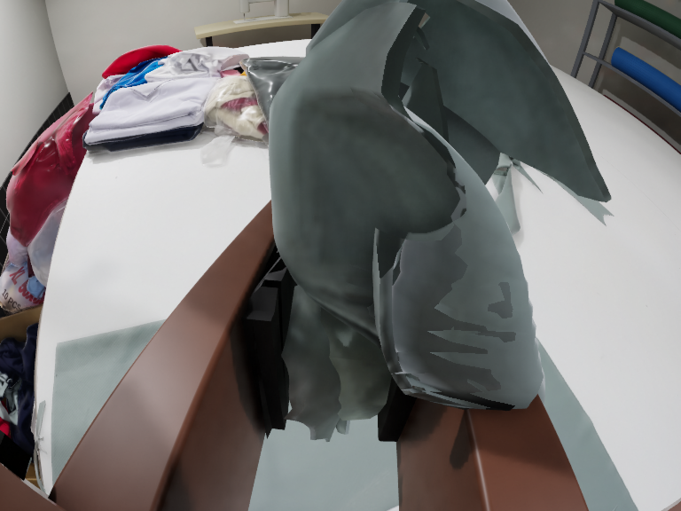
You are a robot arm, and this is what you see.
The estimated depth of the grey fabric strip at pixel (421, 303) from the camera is two centimetres.
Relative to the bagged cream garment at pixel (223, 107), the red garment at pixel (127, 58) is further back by eight centimetres.
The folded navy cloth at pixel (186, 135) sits forty-six centimetres from the camera.
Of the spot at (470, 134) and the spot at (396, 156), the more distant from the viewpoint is the spot at (470, 134).
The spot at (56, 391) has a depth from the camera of twenty centimetres.
